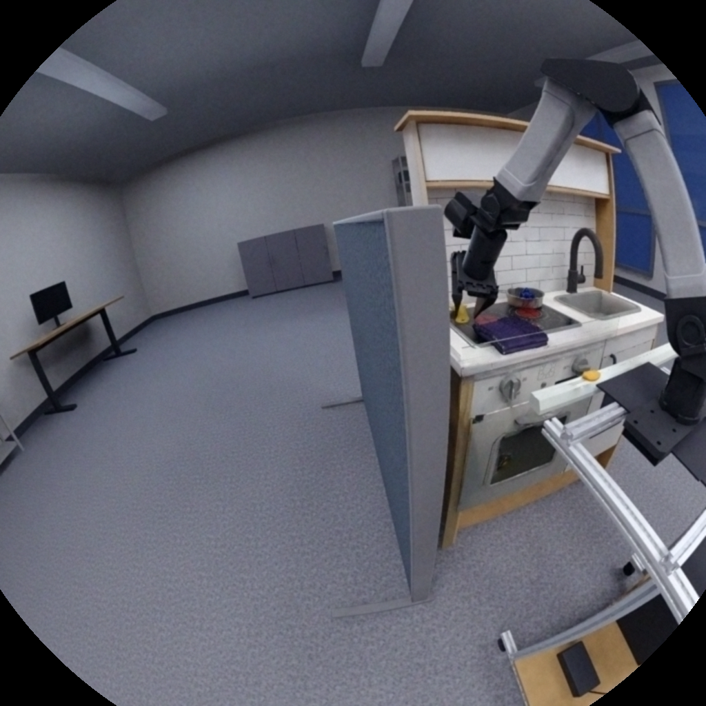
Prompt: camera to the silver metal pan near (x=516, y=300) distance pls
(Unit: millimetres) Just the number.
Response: 595

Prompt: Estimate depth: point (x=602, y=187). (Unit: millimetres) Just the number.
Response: 504

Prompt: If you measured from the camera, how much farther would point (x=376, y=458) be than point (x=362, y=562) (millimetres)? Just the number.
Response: 397

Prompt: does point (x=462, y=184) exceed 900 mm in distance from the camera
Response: no

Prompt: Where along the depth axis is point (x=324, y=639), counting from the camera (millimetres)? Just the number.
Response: 501

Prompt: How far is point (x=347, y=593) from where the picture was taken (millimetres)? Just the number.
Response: 629

